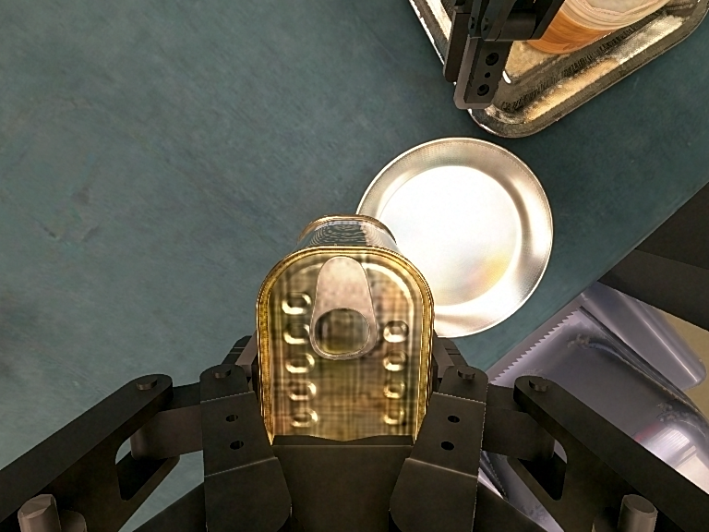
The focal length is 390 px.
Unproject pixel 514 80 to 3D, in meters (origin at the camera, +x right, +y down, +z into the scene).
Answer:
(0.121, -0.140, 0.292)

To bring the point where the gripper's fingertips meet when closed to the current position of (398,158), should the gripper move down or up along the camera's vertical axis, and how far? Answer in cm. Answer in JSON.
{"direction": "up", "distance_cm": 10.3}

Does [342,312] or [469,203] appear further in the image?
[469,203]

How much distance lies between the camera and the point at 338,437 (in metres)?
0.129

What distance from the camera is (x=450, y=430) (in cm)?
7.8

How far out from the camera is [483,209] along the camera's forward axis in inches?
10.65

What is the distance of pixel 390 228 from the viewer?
0.894ft

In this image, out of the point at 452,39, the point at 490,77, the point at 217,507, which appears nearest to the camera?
the point at 217,507

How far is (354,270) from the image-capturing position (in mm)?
113

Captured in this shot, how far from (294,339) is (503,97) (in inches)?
10.49

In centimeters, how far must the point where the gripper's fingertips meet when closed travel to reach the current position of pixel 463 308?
16.0

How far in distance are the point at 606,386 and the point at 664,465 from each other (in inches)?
16.46

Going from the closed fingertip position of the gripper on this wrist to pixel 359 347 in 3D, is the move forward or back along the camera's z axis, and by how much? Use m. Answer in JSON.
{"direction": "back", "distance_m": 0.031}

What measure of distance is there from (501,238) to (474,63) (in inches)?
4.89

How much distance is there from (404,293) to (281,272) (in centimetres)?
3.8

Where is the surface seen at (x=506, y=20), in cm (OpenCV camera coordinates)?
(6.4, -10.3, 16.2)

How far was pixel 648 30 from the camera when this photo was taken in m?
0.282

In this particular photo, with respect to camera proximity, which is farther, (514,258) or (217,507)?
(514,258)

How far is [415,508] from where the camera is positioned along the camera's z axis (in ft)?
0.186

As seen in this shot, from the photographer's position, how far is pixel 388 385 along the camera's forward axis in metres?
0.125

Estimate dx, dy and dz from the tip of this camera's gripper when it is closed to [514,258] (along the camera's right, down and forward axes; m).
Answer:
(0.120, -0.039, 0.127)

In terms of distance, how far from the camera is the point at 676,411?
0.358 m

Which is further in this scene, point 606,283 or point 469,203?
point 606,283

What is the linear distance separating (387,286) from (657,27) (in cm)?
32.0

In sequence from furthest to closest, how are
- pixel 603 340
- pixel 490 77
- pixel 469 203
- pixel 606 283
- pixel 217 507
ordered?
pixel 606 283 → pixel 603 340 → pixel 469 203 → pixel 490 77 → pixel 217 507

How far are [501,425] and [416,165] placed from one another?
0.191 m

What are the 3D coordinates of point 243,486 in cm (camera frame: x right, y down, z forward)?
(-1.7, 3.4, 6.0)
